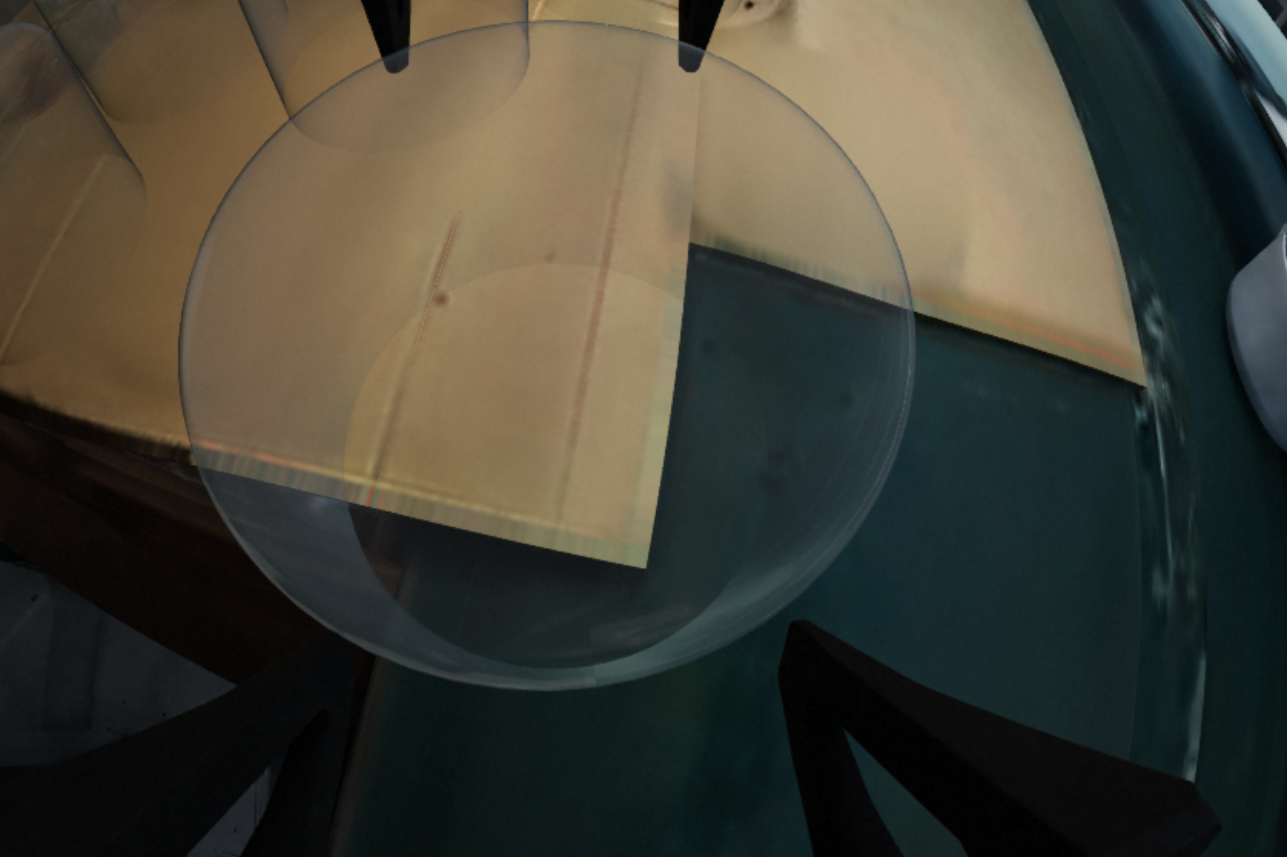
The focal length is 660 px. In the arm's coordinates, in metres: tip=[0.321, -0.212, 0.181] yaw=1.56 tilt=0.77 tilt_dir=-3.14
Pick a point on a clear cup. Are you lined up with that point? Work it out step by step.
Clear cup: pixel (538, 470)
Spot straight below the gripper: (565, 660)
Error right in the picture ≈ -0.004 m
Error up in the picture ≈ 0.030 m
Picture right, in the arm's axes = (cos(yaw), sin(yaw)) = (cos(1.56), sin(1.56)) = (0.011, 1.000)
Picture up, in the arm's axes = (-sin(yaw), cos(yaw)) = (-1.000, 0.011)
Move = error right × picture right + error up × picture up = -0.004 × (0.011, 1.000) + 0.030 × (-1.000, 0.011) = (-0.030, -0.004) m
Target = tip + move = (0.321, -0.212) + (-0.030, -0.004) = (0.291, -0.216) m
Length of the move = √((-0.030)² + (-0.004)²) = 0.030 m
Lined up (within 0.02 m)? 0.030 ≥ 0.02, so no
